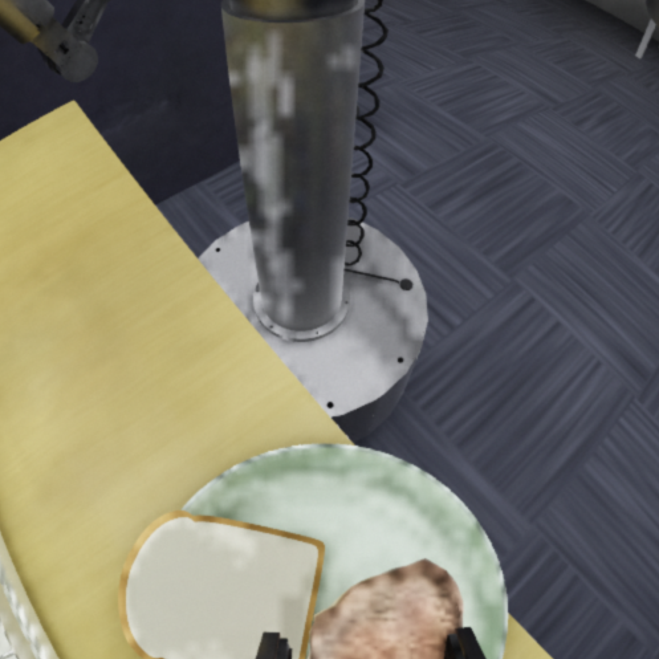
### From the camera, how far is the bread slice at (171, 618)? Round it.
roughly 22 centimetres

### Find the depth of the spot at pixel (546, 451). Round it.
roughly 107 centimetres

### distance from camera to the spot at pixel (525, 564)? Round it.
roughly 93 centimetres

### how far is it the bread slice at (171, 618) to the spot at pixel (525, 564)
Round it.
roughly 96 centimetres

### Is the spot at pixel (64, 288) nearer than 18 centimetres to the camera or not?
no

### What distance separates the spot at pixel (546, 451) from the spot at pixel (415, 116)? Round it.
roughly 135 centimetres

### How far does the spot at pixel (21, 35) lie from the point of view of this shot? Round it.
roughly 48 centimetres

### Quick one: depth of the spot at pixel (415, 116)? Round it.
roughly 175 centimetres

